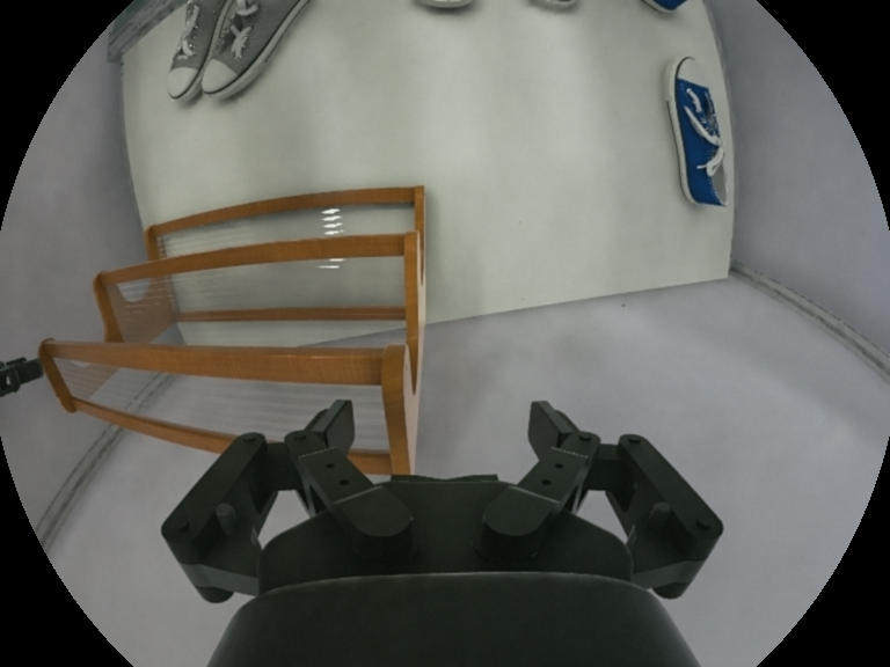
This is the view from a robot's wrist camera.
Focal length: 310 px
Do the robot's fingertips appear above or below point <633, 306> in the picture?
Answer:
Below.
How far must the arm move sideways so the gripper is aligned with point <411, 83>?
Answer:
37 mm left.
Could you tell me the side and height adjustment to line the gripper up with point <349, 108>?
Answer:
121 mm left, 306 mm up.
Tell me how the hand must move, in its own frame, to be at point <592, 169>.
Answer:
217 mm right, 234 mm up, 258 mm forward.
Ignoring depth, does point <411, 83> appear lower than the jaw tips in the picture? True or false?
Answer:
False.
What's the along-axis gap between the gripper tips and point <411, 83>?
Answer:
225 mm.
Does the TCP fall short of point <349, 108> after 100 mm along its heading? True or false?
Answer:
True.
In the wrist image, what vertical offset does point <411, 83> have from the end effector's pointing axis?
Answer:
333 mm up.
